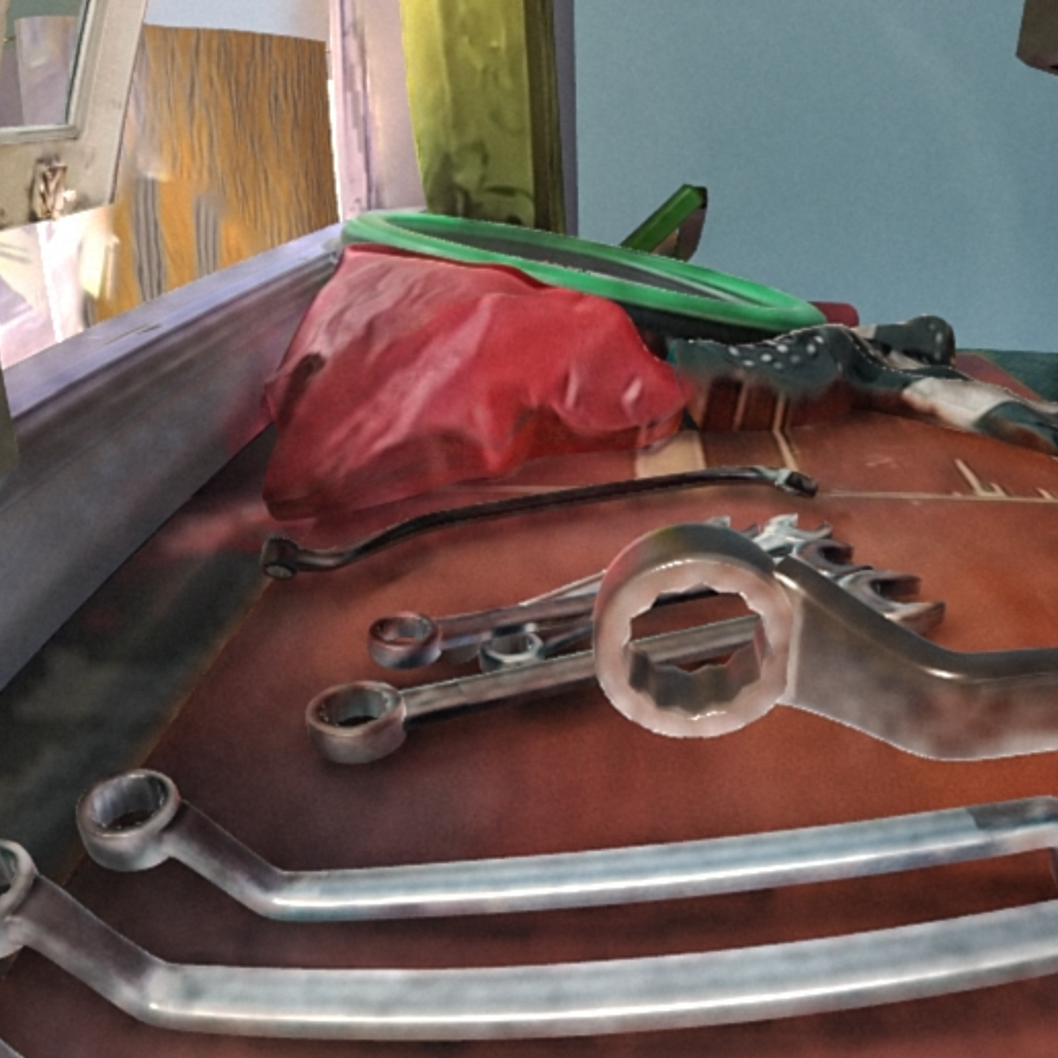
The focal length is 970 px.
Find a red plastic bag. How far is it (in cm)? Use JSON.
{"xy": [507, 382], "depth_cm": 35.5}
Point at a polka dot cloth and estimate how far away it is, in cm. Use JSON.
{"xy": [743, 380], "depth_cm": 40.6}
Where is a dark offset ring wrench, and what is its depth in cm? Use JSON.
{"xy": [940, 689], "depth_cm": 9.6}
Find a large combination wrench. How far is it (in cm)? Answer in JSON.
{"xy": [544, 679], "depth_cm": 22.7}
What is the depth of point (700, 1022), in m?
0.129
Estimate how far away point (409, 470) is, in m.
0.343
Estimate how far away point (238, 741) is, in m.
0.214
